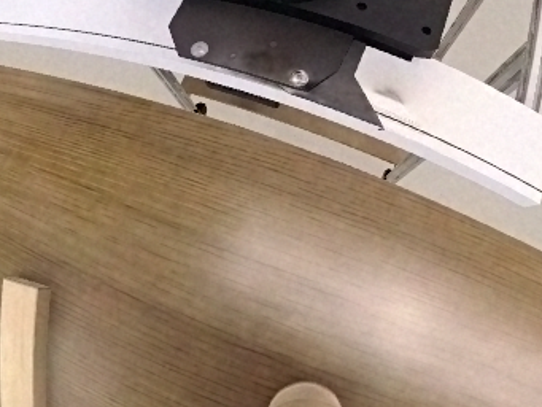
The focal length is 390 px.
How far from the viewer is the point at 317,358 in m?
0.196

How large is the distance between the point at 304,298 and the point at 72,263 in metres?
0.138

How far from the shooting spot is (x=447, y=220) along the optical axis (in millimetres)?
200

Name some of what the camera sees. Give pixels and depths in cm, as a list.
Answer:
- long light wooden block [29, 339]: 19.5 cm

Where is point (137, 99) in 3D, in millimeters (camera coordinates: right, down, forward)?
(-80, -64, 224)

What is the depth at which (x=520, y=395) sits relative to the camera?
0.596 ft

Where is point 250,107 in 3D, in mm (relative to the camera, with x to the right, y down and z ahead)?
(-43, -197, 794)

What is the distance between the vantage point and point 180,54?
233 millimetres

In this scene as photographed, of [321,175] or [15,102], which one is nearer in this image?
[321,175]

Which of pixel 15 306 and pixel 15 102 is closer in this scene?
pixel 15 306

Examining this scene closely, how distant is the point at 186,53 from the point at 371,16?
0.112 meters

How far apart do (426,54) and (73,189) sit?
0.222 meters

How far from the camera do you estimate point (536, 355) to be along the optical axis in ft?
0.605

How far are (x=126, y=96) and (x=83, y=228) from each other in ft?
0.270

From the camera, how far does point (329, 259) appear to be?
0.664ft

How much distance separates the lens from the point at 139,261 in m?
0.211

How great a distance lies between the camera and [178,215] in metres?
0.212
